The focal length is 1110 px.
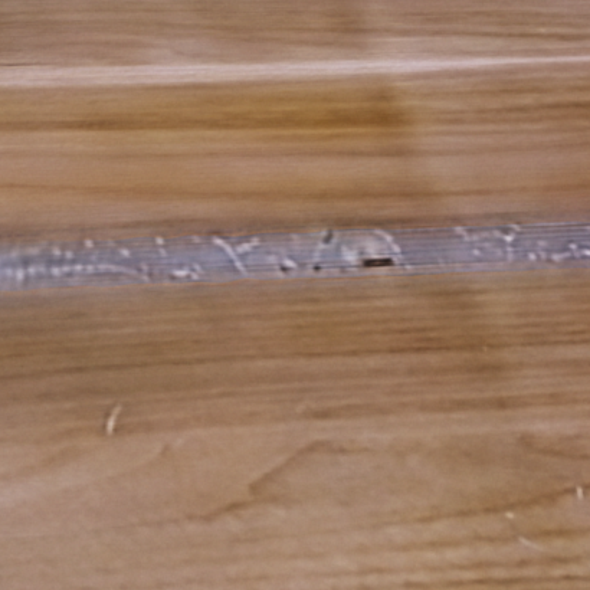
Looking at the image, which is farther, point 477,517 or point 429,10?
point 429,10

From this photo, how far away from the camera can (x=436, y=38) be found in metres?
0.457

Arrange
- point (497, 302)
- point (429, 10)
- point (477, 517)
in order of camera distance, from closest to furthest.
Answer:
point (477, 517) < point (497, 302) < point (429, 10)

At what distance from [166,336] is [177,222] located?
50mm

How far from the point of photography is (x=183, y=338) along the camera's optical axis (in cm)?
36.6

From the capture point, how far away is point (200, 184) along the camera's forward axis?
40.9cm

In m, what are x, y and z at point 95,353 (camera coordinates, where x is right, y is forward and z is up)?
(-0.064, 0.363, -0.019)

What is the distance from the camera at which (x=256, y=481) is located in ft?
1.090

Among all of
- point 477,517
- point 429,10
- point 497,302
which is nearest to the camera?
point 477,517

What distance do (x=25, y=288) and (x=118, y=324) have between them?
1.46 inches

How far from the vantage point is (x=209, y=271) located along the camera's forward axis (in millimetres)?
383

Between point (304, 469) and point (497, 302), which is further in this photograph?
point (497, 302)

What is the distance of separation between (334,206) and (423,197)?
33mm

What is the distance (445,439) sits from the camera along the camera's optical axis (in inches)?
13.33

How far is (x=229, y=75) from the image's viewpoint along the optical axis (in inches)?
17.59

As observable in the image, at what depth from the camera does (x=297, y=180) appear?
0.409 meters

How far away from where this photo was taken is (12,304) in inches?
14.86

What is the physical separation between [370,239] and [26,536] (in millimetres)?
151

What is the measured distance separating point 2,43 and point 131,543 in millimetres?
238

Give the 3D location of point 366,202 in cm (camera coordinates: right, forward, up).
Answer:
(2.6, 40.1, 3.4)

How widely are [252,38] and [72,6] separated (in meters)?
0.081

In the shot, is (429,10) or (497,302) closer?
(497,302)

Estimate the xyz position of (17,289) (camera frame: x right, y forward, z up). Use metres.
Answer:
(-0.094, 0.381, 0.002)
